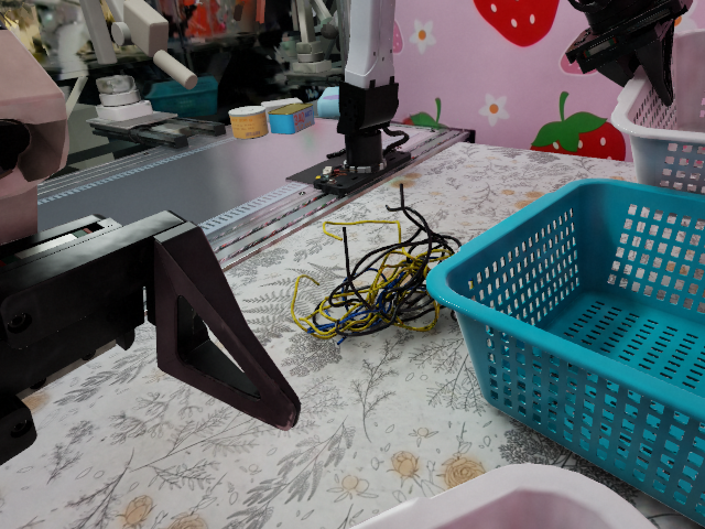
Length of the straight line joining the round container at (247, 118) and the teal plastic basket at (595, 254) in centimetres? 80.8
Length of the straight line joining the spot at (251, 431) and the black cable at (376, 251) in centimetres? 18.2
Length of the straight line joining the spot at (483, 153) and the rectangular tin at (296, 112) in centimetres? 43.3
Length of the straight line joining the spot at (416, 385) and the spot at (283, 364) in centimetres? 11.7
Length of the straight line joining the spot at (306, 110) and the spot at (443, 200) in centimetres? 53.3
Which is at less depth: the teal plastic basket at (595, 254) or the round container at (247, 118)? teal plastic basket
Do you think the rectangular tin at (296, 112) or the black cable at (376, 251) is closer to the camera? black cable
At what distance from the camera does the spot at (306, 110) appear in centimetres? 111.1
